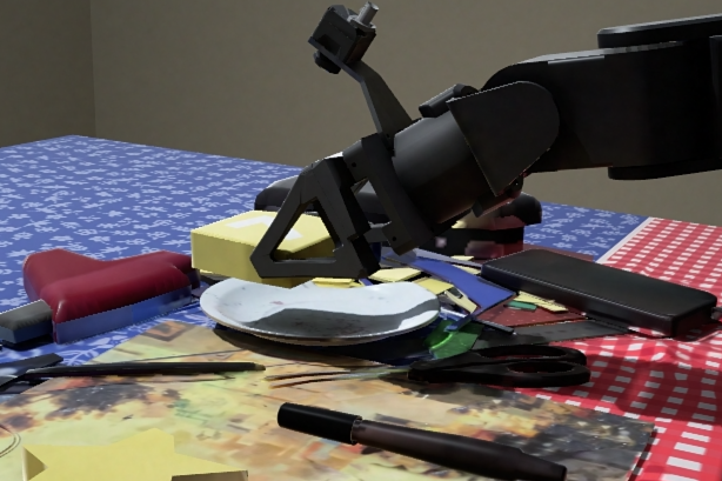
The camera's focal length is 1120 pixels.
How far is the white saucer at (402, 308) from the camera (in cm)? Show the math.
Physical size ≈ 14.8 cm
Edge pixels: (202, 310), (439, 315)
Size in the image = √((439 − 202)² + (315 − 310)²) = 237 px
Depth = focal length × physical size / size in the image = 1120 × 14.8 / 237 = 69.9 cm
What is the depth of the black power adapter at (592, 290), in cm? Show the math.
Physical size ≈ 16.9 cm
Edge pixels: (484, 262), (709, 321)
Size in the image = √((709 − 484)² + (321 − 262)²) = 233 px
Depth = focal length × physical size / size in the image = 1120 × 16.9 / 233 = 81.2 cm
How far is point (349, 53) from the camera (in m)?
0.624
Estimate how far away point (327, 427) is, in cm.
55.3
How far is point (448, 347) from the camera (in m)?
0.698
